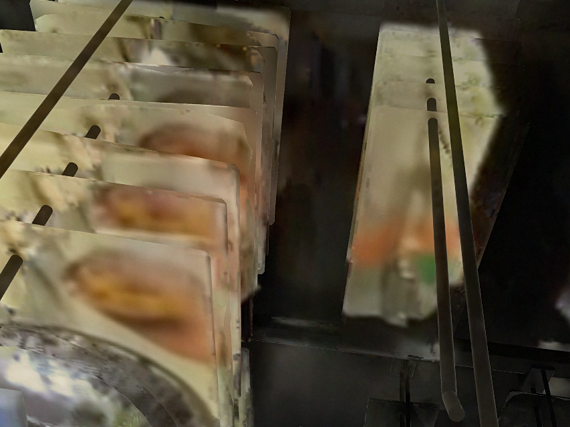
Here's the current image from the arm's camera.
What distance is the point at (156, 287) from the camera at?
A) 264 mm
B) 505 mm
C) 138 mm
A

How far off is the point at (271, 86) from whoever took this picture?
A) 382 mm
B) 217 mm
A

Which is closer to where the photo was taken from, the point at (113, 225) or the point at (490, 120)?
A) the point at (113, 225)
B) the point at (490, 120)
A

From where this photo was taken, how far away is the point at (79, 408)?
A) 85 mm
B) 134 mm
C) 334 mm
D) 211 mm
C

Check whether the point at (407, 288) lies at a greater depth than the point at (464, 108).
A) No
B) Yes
B

